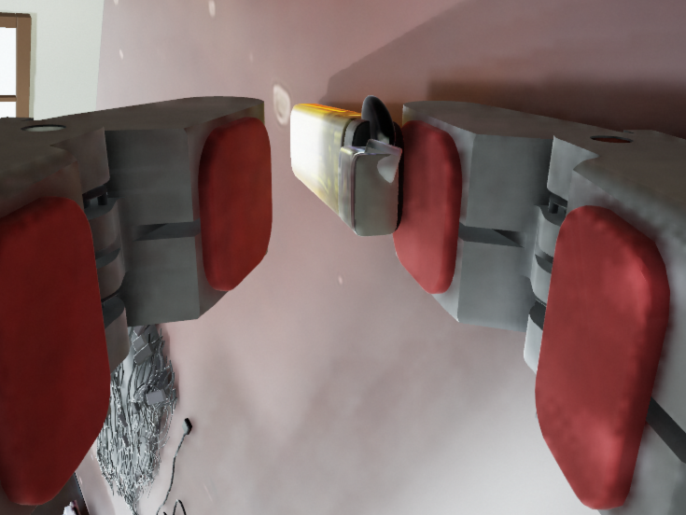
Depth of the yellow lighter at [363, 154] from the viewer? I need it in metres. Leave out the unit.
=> 0.112
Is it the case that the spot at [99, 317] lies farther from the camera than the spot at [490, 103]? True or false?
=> false
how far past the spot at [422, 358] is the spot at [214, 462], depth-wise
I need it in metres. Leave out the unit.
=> 0.157
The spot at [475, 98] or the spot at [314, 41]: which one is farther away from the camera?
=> spot at [314, 41]
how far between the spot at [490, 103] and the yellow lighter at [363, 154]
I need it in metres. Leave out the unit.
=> 0.050
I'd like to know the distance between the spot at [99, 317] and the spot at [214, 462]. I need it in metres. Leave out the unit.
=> 0.286
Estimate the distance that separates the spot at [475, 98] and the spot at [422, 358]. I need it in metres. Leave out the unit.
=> 0.076
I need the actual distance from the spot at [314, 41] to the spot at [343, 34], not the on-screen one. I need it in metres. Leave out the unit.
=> 0.016
